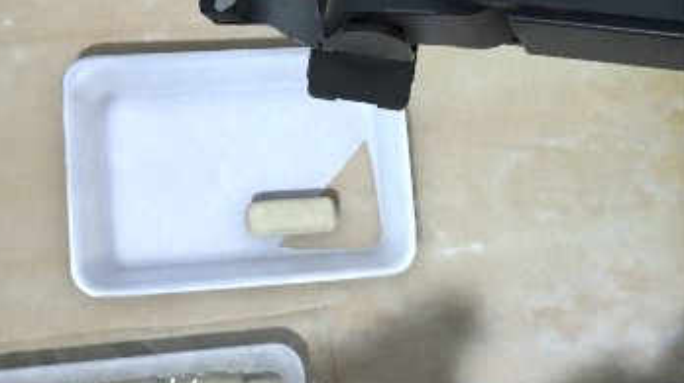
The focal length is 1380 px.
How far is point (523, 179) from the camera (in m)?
1.051
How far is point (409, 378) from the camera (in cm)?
100.6
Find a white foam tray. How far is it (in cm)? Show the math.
Pixel: (158, 230)
Opposite edges: (65, 178), (410, 161)
Span in the image = sqrt((410 - 65)**2 + (178 - 161)**2) = 345 px
True span ~ 24.4 cm
Depth = focal length * true span / span in the image = 1380 * 24.4 / 345 = 97.6 cm
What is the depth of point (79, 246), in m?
0.956
